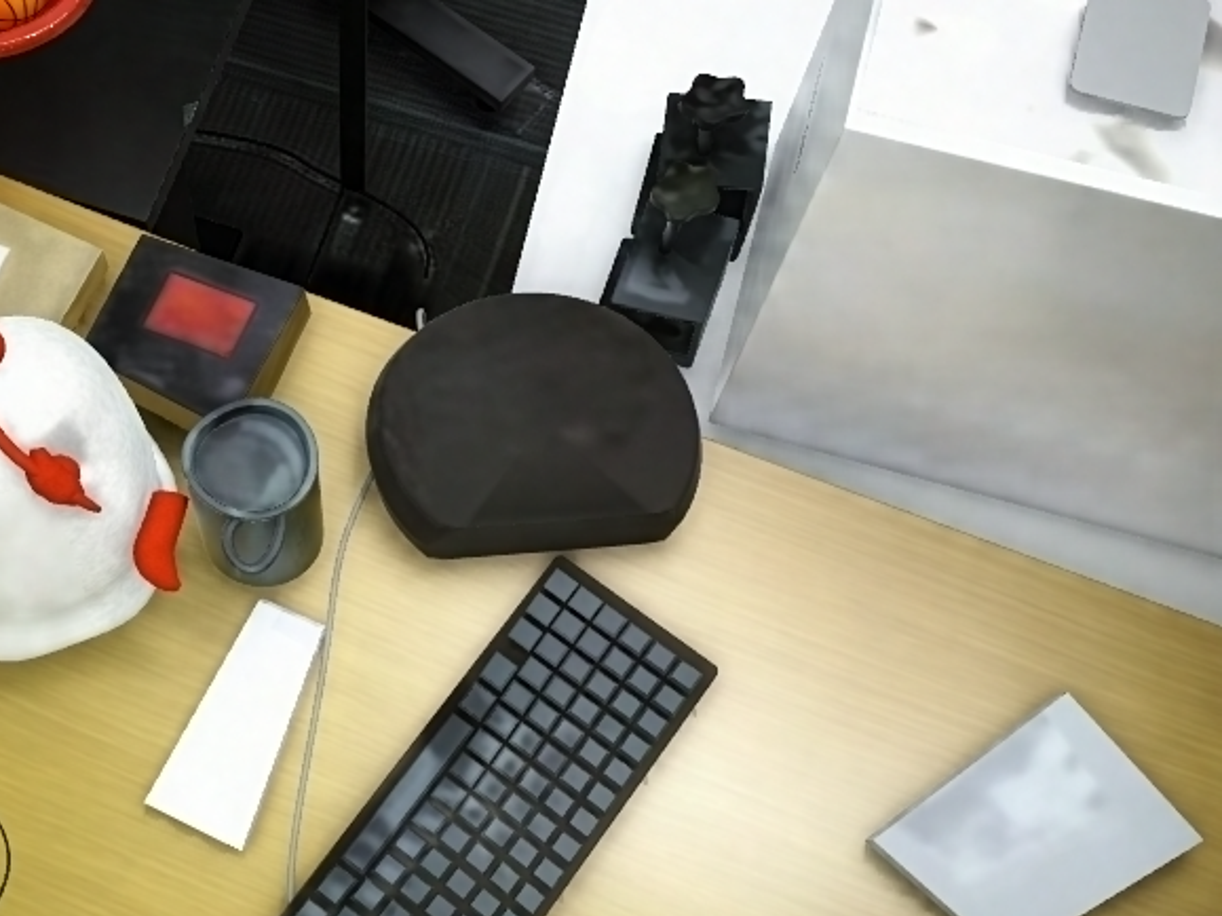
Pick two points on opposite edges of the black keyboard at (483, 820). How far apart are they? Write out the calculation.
Physical span ≈ 12.7 cm
Edges: (401, 757), (567, 885)
Span in the image = √((567 − 401)² + (885 − 757)²) = 210 px
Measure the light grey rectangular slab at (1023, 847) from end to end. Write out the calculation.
Physical span ≈ 15.2 cm
Edges: (942, 909), (1133, 764)
Span in the image = √((1133 − 942)² + (909 − 764)²) = 240 px
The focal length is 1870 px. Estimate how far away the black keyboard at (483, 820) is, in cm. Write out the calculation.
Distance = focal length × physical span / span in the image = 1870 × 12.7 / 210 = 113.1 cm
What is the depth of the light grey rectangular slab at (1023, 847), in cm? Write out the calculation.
Distance = focal length × physical span / span in the image = 1870 × 15.2 / 240 = 118.4 cm
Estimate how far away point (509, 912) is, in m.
1.103
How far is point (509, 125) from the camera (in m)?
2.229
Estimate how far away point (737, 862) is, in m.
1.143
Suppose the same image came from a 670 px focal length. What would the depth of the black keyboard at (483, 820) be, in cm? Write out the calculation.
Distance = focal length × physical span / span in the image = 670 × 12.7 / 210 = 40.5 cm
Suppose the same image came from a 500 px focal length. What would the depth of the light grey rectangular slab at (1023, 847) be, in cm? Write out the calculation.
Distance = focal length × physical span / span in the image = 500 × 15.2 / 240 = 31.7 cm
